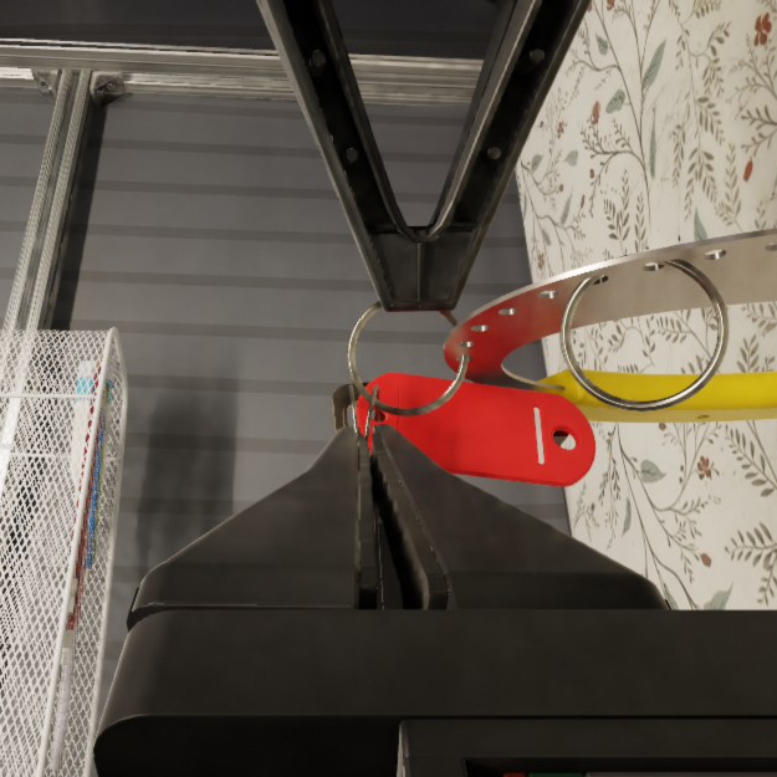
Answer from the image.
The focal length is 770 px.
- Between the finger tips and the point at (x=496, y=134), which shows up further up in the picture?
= The point at (x=496, y=134)
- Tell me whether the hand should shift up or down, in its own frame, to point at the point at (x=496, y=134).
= up
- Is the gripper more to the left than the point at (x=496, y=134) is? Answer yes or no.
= Yes
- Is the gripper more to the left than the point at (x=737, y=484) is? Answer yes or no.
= Yes
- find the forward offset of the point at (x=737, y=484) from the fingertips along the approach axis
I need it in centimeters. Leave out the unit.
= 18.8
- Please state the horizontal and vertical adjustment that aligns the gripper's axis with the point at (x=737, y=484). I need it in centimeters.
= right: 19.2, down: 14.2
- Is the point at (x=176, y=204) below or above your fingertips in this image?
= Above
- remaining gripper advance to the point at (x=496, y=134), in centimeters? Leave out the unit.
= 2.5
